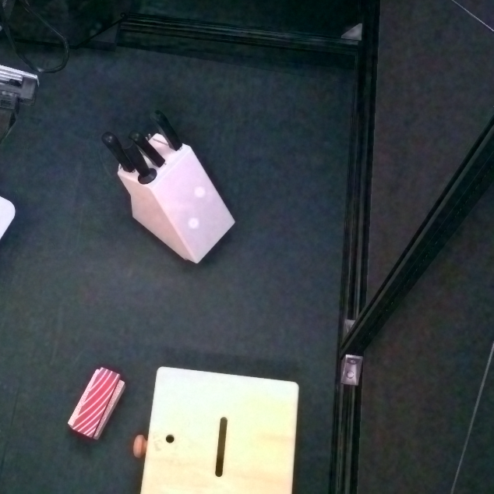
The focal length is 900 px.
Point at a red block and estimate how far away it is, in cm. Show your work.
Location: (96, 399)
Edges: (81, 434), (112, 370)
Size in pixels = sqrt((112 - 81)^2 + (434 - 370)^2) = 71 px
Real size ≈ 7.7 cm
Distance = focal length * real size / size in pixels = 900 * 7.7 / 71 = 97.6 cm
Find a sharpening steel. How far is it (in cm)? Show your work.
Location: (131, 152)
Edges: (122, 143), (151, 181)
Size in pixels = sqrt((151 - 122)^2 + (181 - 143)^2) = 48 px
Real size ≈ 5.6 cm
Distance = focal length * real size / size in pixels = 900 * 5.6 / 48 = 105.0 cm
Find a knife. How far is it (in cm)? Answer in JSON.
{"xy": [164, 128], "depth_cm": 100.5}
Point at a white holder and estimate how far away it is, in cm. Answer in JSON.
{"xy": [175, 199], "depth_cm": 103.5}
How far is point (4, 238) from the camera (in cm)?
112.3
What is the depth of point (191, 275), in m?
1.108
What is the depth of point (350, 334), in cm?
99.6
